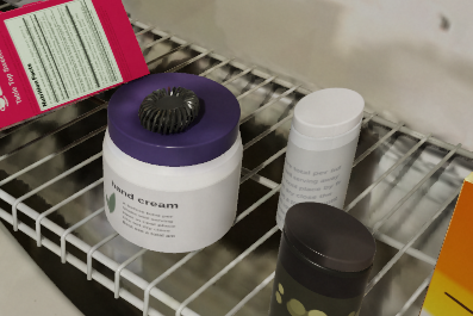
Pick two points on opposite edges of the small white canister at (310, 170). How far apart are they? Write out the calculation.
Real size ≈ 4.2 cm
Endpoints: (283, 166), (350, 177)
Size in pixels = √((350 − 283)² + (177 − 166)²) = 68 px
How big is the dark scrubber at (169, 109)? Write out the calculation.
Real size ≈ 3.7 cm
Endpoints: (138, 112), (199, 107)
Size in pixels = √((199 − 138)² + (112 − 107)²) = 61 px
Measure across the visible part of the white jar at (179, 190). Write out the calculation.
Real size ≈ 8.8 cm
Endpoints: (103, 189), (238, 192)
Size in pixels = √((238 − 103)² + (192 − 189)²) = 135 px
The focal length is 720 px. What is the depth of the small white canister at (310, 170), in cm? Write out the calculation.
Distance = focal length × real size / size in pixels = 720 × 4.2 / 68 = 44.5 cm
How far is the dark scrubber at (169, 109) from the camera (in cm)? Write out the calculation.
Distance = focal length × real size / size in pixels = 720 × 3.7 / 61 = 43.7 cm
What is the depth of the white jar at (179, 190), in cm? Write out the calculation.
Distance = focal length × real size / size in pixels = 720 × 8.8 / 135 = 46.9 cm
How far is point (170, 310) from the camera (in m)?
1.015
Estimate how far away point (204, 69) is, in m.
0.765
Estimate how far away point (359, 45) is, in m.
0.632
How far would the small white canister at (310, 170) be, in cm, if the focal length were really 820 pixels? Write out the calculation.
Distance = focal length × real size / size in pixels = 820 × 4.2 / 68 = 50.6 cm
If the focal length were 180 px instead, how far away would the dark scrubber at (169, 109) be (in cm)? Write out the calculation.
Distance = focal length × real size / size in pixels = 180 × 3.7 / 61 = 10.9 cm
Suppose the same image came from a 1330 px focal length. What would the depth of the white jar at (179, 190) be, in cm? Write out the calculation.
Distance = focal length × real size / size in pixels = 1330 × 8.8 / 135 = 86.7 cm
